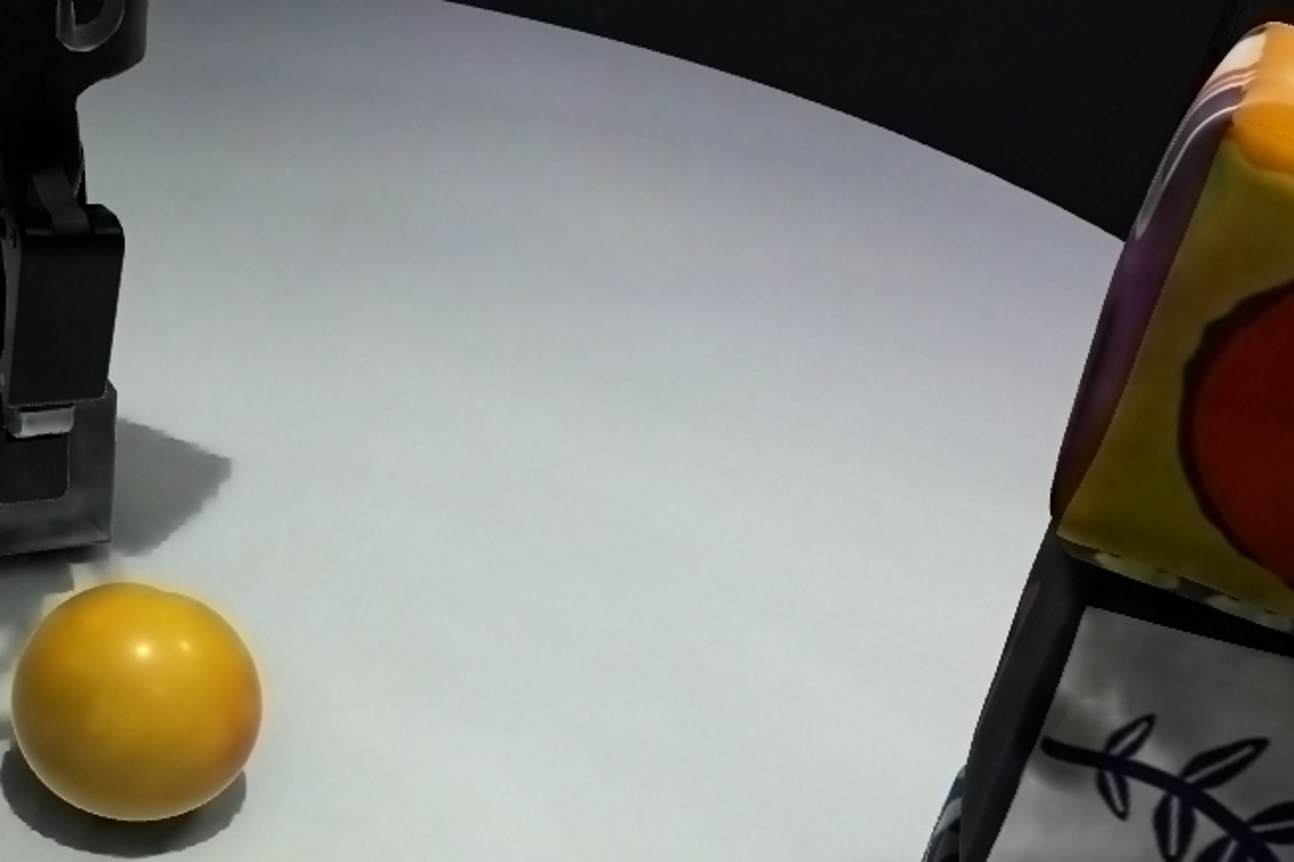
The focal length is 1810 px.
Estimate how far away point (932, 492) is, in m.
0.679
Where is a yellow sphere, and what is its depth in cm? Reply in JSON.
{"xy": [119, 662], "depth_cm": 43.1}
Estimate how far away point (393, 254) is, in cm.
79.0
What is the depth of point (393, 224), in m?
0.818
